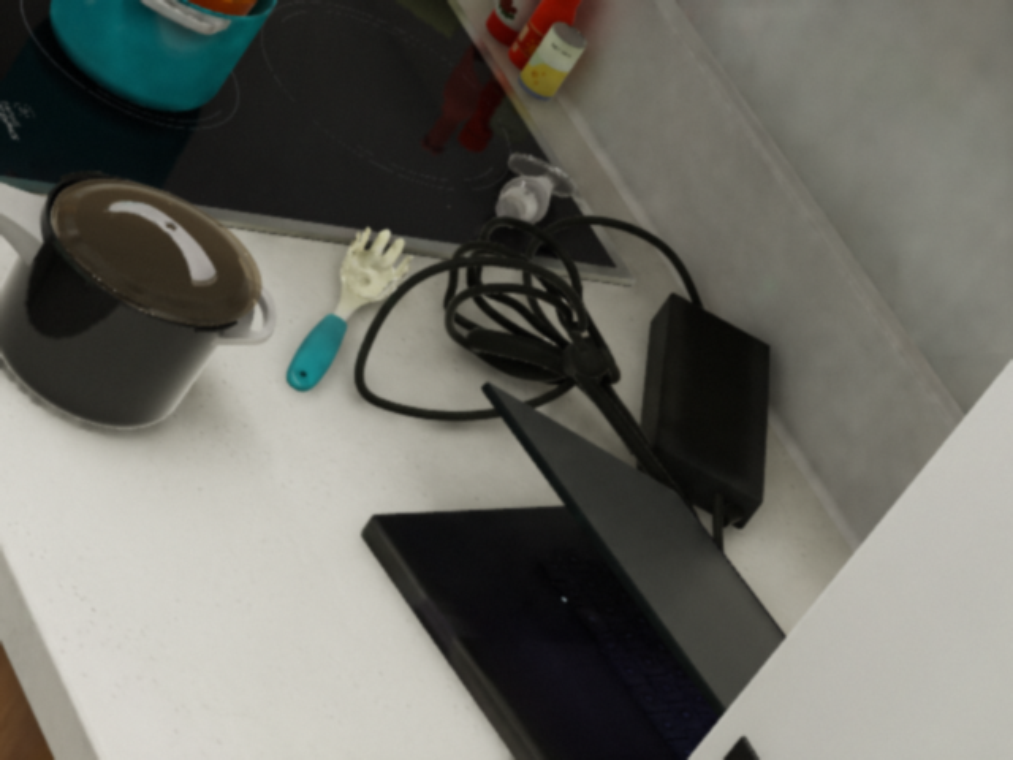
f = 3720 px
[request] would the small yellow container near (534, 81) be more than 0.2 ft across
A. Yes
B. No
[reply] B
[request] Estimate how far the black power adapter near (701, 445) lies from the black pot near (41, 342) in the physical scene.
A. 0.7 ft
B. 1.5 ft
C. 1.0 ft
[reply] B
[request] Which one is more in the foreground, the black pot near (41, 342) or the black power adapter near (701, 445)?
A. the black pot
B. the black power adapter
[reply] A
